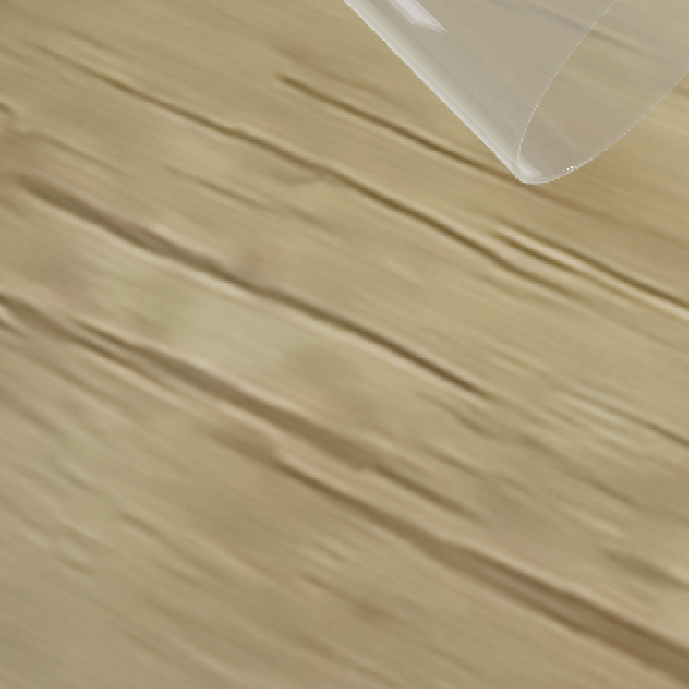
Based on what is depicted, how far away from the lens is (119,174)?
249 millimetres

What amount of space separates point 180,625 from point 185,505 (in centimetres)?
2.4

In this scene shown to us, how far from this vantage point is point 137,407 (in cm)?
23.2

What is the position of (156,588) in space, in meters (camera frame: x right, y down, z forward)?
(-0.037, 0.049, 0.221)

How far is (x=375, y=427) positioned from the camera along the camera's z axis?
22.5 cm

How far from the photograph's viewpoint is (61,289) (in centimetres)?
24.3

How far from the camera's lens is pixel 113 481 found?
0.749ft

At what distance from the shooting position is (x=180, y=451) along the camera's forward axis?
228 mm

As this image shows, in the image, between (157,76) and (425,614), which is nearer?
(425,614)

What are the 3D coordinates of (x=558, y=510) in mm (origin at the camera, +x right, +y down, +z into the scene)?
(43, 34, 215)

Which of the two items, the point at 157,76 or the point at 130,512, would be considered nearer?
the point at 130,512

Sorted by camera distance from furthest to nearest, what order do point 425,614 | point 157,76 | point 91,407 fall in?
point 157,76 → point 91,407 → point 425,614

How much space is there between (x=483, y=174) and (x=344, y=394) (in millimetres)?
58

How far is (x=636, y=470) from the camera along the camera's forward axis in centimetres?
21.6

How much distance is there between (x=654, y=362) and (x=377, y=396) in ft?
0.19

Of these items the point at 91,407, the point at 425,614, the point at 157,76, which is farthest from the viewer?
the point at 157,76

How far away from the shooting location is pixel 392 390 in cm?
22.7

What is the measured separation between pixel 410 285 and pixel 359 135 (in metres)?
0.04

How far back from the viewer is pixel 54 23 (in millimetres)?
263

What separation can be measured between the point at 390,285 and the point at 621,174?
5.7 centimetres

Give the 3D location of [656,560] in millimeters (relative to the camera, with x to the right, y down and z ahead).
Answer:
(62, 43, 210)

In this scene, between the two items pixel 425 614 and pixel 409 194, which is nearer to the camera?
pixel 425 614

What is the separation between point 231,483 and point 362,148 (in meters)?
0.08
